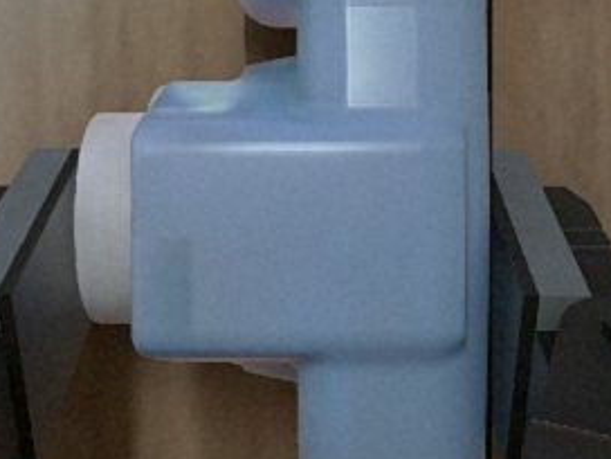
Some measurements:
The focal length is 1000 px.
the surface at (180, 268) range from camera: 10.1 cm
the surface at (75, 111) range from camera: 15.5 cm
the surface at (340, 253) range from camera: 10.1 cm
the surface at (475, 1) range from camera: 10.5 cm
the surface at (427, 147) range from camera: 10.0 cm
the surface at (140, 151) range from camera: 10.0 cm
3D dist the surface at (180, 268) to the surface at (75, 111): 6.3 cm
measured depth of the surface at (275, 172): 10.0 cm
